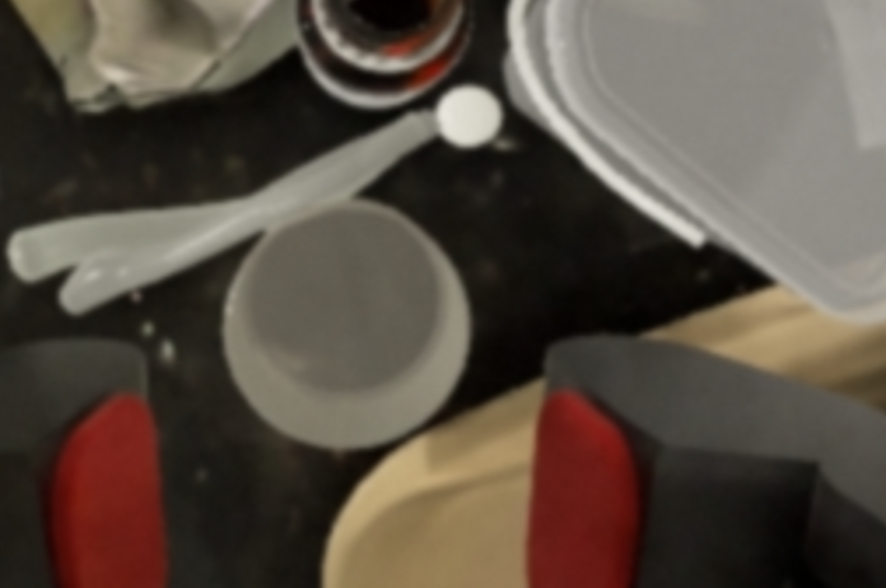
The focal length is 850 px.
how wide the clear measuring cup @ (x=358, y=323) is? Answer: 4.6 cm
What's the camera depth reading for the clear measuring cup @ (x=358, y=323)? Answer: 16.1 cm
